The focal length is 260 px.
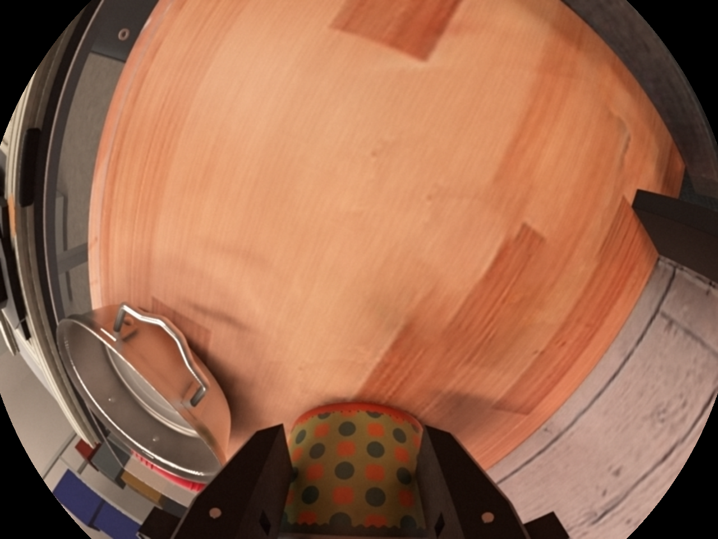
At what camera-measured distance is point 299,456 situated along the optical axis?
7.8 cm

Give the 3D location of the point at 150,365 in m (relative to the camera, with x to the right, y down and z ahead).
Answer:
(-0.074, 0.034, 0.067)

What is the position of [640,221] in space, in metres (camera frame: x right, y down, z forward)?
(0.130, -0.022, 0.068)

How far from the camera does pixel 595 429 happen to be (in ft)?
0.247

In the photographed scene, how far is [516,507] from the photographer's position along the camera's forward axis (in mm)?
87

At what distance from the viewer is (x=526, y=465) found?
102 mm

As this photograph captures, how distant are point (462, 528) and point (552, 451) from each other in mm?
120

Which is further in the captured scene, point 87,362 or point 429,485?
point 87,362

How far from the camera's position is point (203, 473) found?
94mm

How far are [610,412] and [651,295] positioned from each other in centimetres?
6.3

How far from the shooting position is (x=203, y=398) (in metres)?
0.081

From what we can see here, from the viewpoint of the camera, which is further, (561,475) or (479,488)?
(561,475)

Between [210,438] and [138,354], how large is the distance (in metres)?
0.041

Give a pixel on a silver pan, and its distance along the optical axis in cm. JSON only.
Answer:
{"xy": [143, 371], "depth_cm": 6.2}

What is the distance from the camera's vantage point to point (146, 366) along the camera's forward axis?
6.5 cm

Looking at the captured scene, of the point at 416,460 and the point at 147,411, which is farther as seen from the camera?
the point at 147,411

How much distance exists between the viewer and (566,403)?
0.335 ft

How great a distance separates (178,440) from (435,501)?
0.508ft
